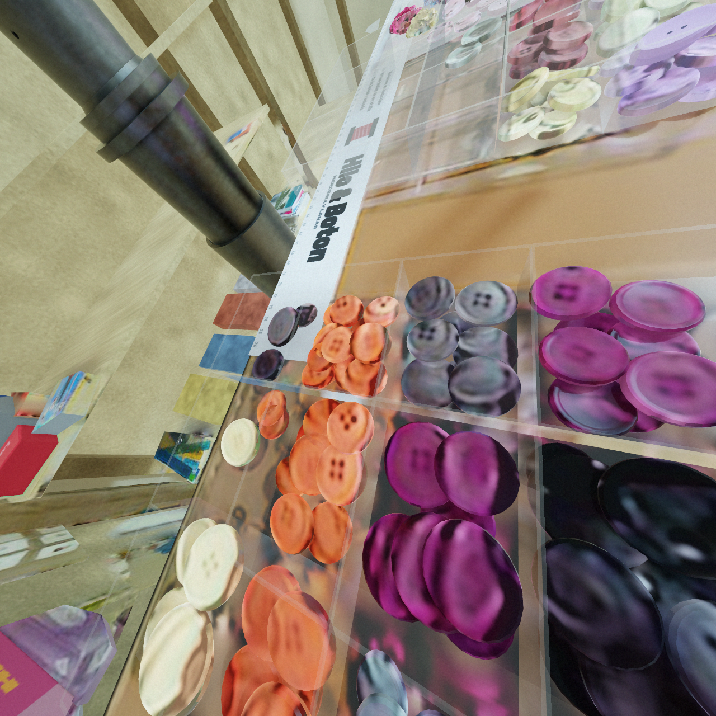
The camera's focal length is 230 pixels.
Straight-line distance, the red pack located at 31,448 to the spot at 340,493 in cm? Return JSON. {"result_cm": 81.2}
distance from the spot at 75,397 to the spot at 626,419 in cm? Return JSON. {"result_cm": 84.5}
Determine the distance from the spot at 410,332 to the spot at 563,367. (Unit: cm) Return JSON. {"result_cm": 5.3}
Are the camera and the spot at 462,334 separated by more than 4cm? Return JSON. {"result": true}
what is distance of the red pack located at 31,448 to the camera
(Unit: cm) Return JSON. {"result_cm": 48.2}
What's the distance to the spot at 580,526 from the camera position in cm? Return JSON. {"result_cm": 6.2}
